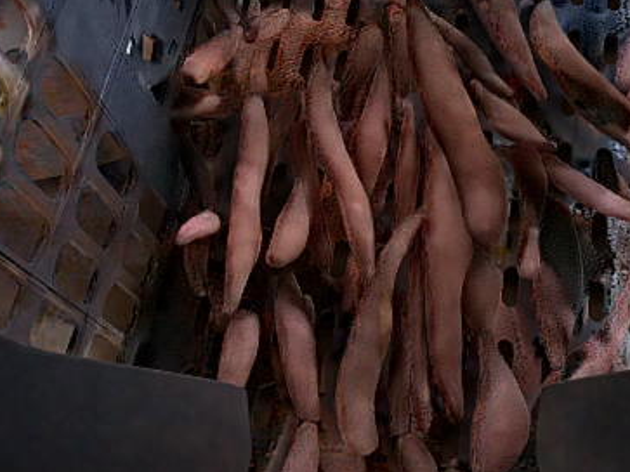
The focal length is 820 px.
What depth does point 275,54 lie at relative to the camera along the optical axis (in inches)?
20.10

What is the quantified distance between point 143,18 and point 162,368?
0.182 metres

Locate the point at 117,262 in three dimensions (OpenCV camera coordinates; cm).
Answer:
(-8.8, 1.1, 38.1)

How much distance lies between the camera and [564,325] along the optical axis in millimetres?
394

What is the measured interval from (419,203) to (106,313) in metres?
0.182

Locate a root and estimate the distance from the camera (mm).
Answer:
(483,217), 382 mm

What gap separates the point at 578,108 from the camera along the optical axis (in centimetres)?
41.8

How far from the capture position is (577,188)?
1.325 feet

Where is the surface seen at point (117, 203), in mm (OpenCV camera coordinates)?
(-87, -15, 370)

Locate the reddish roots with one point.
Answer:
(542, 222)

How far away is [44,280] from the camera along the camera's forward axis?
31.9cm

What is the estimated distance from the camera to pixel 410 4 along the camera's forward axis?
392 millimetres

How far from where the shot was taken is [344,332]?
437mm

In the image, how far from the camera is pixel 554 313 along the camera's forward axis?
39.6 cm
